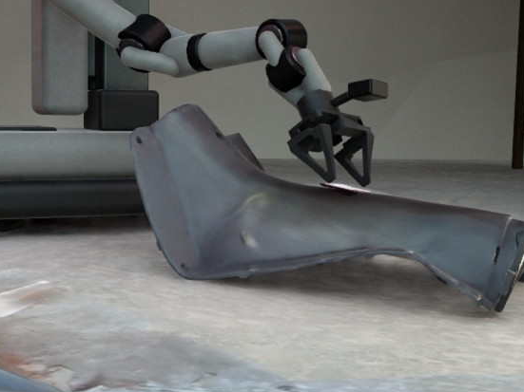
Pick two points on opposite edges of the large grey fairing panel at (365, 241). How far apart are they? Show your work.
Real size ≈ 52.0 cm
Edges: (136, 175), (514, 285)
Size in pixels = sqrt((514 - 136)^2 + (285 - 175)^2) = 394 px
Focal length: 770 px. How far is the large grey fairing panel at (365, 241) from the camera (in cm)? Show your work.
Depth = focal length * real size / size in pixels = 770 * 52.0 / 394 = 101.6 cm
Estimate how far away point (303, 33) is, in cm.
118.3
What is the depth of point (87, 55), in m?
1.55
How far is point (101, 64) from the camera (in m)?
1.58
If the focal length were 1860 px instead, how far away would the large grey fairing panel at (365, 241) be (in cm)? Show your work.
Depth = focal length * real size / size in pixels = 1860 * 52.0 / 394 = 245.5 cm
